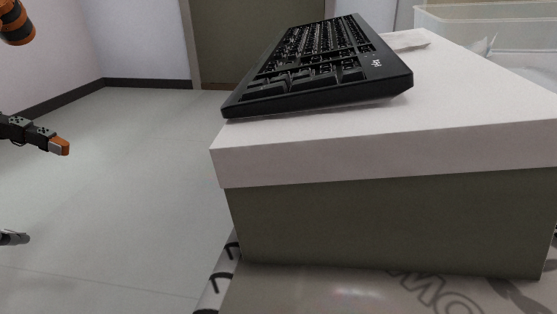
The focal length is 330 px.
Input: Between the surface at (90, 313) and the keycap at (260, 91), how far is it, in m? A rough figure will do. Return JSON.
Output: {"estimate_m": 0.78}
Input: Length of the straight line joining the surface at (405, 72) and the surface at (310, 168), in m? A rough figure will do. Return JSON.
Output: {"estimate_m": 0.09}
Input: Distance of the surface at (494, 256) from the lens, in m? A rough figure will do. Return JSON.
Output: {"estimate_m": 0.23}
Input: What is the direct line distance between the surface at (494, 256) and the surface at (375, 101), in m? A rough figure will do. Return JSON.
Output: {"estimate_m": 0.14}
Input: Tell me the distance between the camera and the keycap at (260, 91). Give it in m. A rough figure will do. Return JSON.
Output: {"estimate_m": 0.25}
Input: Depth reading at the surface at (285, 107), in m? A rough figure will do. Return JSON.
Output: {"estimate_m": 0.24}
